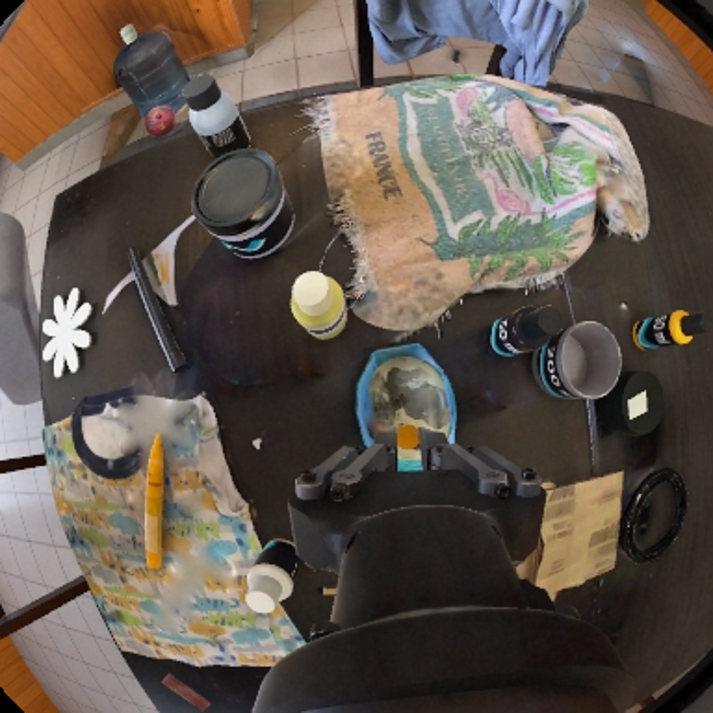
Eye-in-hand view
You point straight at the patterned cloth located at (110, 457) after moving 292 mm left and 56 mm down.
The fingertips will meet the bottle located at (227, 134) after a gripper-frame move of 165 mm left, 253 mm up and 57 mm forward.
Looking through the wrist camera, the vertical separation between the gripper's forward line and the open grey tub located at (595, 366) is 33 mm up.
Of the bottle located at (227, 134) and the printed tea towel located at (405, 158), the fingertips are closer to the printed tea towel.
